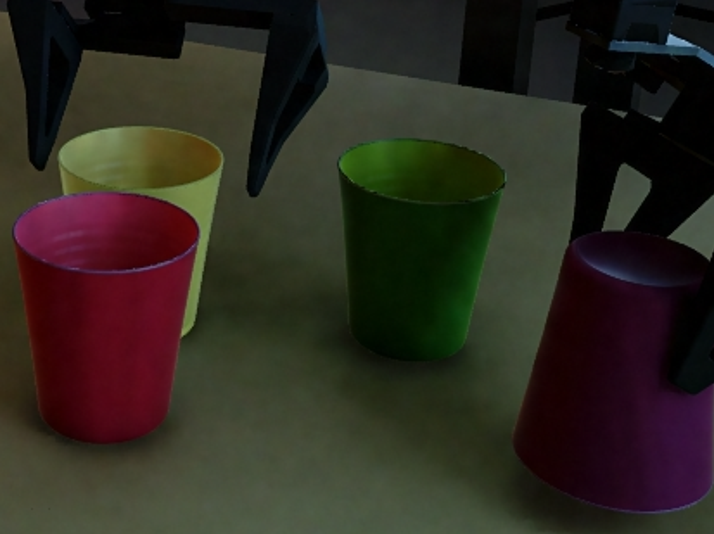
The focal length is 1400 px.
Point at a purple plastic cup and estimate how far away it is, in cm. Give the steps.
Pixel: (612, 332)
Edges: (611, 509), (617, 230)
Span in pixels = √((617 − 611)² + (509 − 230)²) = 279 px
Real span ≈ 10.4 cm
Depth = focal length × real span ÷ span in pixels = 1400 × 10.4 ÷ 279 = 52.2 cm
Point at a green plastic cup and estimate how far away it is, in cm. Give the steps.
Pixel: (395, 268)
Edges: (421, 139), (421, 362)
Span in pixels = 362 − 139 = 223 px
Real span ≈ 10.6 cm
Depth = focal length × real span ÷ span in pixels = 1400 × 10.6 ÷ 223 = 66.5 cm
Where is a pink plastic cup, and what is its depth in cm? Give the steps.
Pixel: (106, 353)
Edges: (106, 191), (106, 443)
Span in pixels = 443 − 191 = 252 px
Real span ≈ 10.6 cm
Depth = focal length × real span ÷ span in pixels = 1400 × 10.6 ÷ 252 = 58.9 cm
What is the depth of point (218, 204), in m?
0.806
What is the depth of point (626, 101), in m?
1.119
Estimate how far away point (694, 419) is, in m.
0.512
